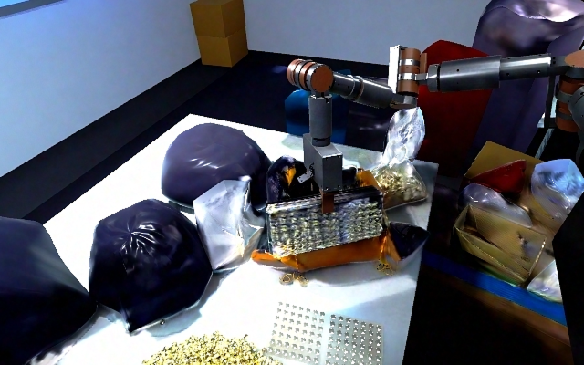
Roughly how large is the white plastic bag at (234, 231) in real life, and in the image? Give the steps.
Actual size ≈ 25.5 cm
Endpoints: (214, 186), (247, 261)
Apparent size = √((247 − 214)² + (261 − 186)²) = 82 px
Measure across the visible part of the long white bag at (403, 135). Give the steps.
Actual size ≈ 13.8 cm
Endpoints: (386, 134), (424, 137)
Apparent size = √((424 − 386)² + (137 − 134)²) = 38 px
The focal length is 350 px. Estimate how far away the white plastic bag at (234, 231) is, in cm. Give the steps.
Depth = focal length × actual size / apparent size = 350 × 25.5 / 82 = 108.8 cm
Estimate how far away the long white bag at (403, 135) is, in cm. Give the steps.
Depth = focal length × actual size / apparent size = 350 × 13.8 / 38 = 127.1 cm
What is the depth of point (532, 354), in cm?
113.0
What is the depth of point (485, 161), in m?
1.667
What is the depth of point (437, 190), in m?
1.580
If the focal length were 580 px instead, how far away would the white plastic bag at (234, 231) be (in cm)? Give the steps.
Depth = focal length × actual size / apparent size = 580 × 25.5 / 82 = 180.4 cm
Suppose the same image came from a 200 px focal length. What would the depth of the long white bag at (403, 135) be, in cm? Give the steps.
Depth = focal length × actual size / apparent size = 200 × 13.8 / 38 = 72.6 cm
